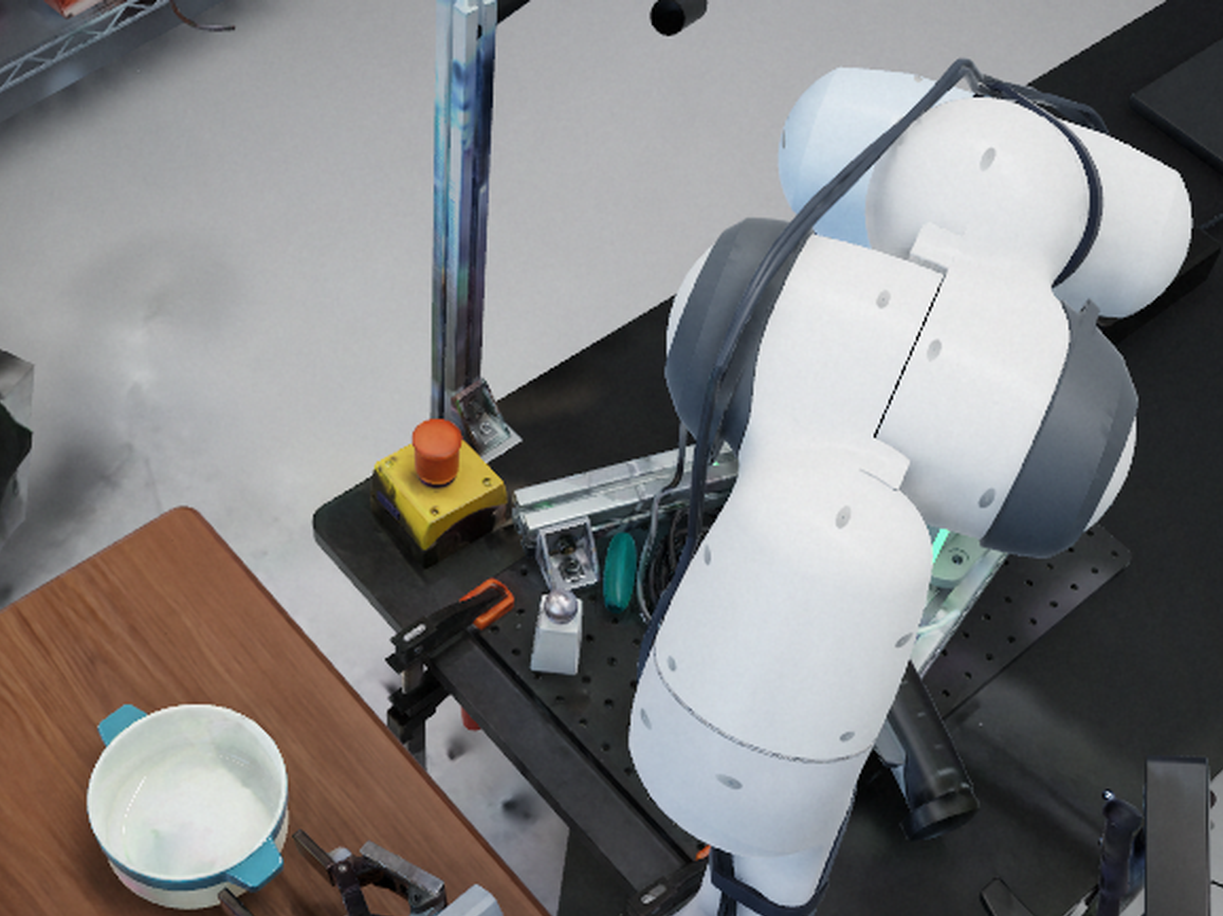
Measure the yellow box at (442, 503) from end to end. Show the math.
True size ≈ 9.2 cm
Edge pixels: (398, 450), (474, 541)
Size in the image = sqrt((474 - 398)^2 + (541 - 450)^2) = 119 px
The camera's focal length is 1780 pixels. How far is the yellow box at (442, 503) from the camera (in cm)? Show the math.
Depth = focal length * true size / size in the image = 1780 * 9.2 / 119 = 137.6 cm
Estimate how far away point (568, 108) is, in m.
2.726
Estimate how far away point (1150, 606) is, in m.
1.412
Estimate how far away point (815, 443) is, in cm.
77.9
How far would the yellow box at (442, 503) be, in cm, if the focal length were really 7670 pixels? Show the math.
Depth = focal length * true size / size in the image = 7670 * 9.2 / 119 = 593.0 cm
